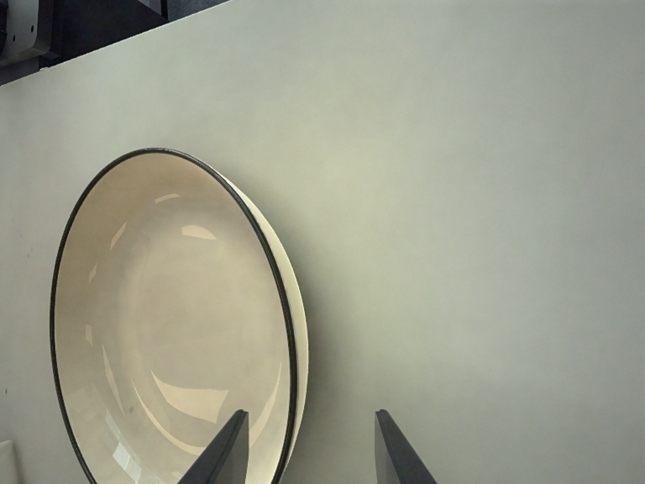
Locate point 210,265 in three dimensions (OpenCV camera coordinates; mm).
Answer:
(-58, 12, 166)

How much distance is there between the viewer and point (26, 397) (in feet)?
0.973

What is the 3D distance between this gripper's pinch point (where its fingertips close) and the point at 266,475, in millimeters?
75

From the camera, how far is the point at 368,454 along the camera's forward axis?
131 mm

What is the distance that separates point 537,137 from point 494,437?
100 mm

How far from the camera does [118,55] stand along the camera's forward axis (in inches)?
8.86

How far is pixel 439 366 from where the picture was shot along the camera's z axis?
117mm

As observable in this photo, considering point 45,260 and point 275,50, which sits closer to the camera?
point 275,50

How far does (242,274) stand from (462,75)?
4.82 inches

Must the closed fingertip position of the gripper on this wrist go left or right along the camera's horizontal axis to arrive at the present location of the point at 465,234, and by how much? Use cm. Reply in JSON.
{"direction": "right", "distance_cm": 5.3}

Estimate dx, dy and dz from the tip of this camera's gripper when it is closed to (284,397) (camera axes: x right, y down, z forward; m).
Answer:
(-0.014, 0.021, 0.061)

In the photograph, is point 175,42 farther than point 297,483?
Yes

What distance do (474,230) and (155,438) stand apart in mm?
201

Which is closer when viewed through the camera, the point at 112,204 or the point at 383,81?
the point at 383,81

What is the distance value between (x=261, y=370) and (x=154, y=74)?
0.626ft

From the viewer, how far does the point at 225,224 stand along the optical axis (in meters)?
0.162

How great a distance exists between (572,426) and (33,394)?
394mm

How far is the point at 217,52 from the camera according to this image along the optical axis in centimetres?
17.6

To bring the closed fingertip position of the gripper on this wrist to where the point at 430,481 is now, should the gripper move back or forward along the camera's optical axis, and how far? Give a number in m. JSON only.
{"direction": "back", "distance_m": 0.024}

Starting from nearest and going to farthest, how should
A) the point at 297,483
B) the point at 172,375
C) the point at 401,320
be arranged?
the point at 401,320, the point at 297,483, the point at 172,375

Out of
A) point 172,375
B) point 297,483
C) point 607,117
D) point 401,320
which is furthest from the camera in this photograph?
point 172,375

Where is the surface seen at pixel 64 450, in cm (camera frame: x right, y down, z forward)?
(-20.7, 16.8, 25.9)

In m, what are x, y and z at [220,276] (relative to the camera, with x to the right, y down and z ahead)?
(-0.051, 0.018, 0.162)

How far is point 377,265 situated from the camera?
0.130 metres

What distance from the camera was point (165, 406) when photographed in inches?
7.15

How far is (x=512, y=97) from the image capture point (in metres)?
0.107

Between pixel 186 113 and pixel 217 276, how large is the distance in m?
0.099
